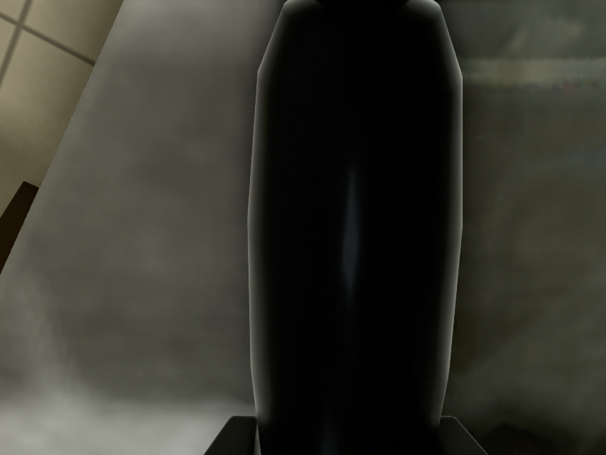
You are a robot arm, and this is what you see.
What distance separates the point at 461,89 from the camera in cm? 6.4 cm.
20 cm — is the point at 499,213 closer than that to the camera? Yes.
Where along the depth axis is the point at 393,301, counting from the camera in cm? 6.7 cm.
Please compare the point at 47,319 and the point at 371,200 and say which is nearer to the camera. The point at 371,200.
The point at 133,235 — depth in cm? 9.3 cm.
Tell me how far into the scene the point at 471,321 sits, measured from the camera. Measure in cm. 10.1 cm.
